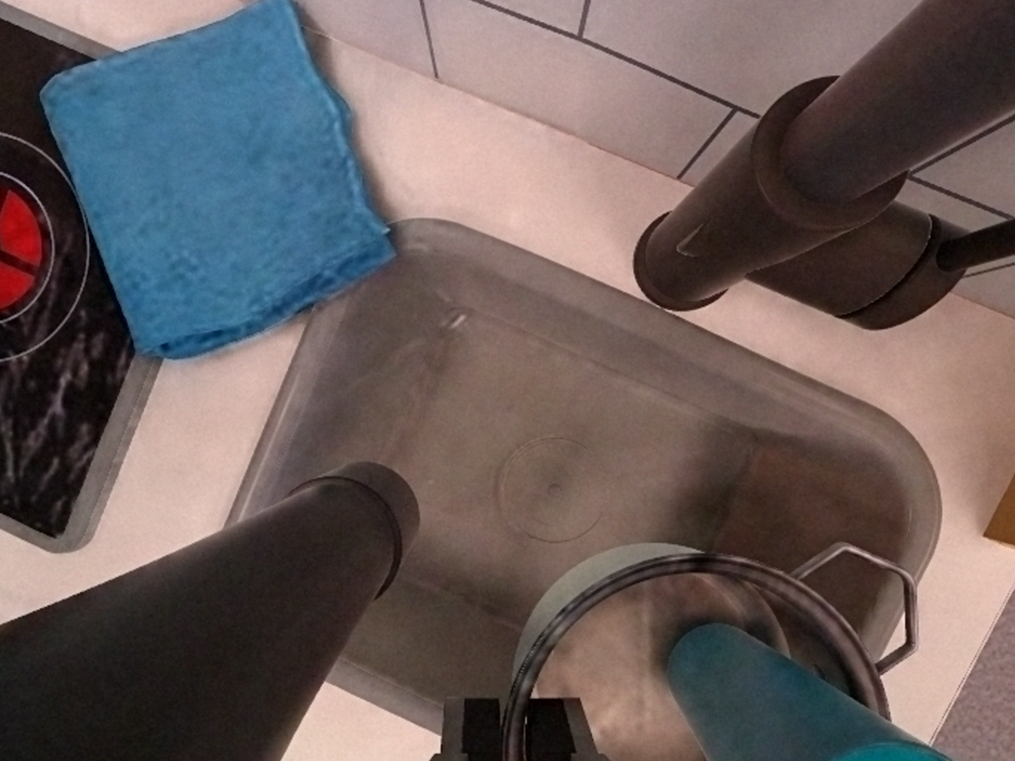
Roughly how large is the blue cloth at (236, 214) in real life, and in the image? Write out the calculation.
True span: about 11.0 cm
Edge pixels: (168, 37), (279, 324)
Apparent span = sqrt((279 - 168)^2 + (324 - 37)^2) = 308 px
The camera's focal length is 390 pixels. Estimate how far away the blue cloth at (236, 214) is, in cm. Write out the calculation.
Distance from the camera = focal length * true span / apparent span = 390 * 11.0 / 308 = 13.9 cm
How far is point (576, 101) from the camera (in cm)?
13.1
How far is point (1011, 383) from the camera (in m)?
0.142
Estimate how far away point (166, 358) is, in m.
0.152
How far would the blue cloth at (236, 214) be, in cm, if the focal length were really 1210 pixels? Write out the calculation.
Distance from the camera = focal length * true span / apparent span = 1210 * 11.0 / 308 = 43.2 cm
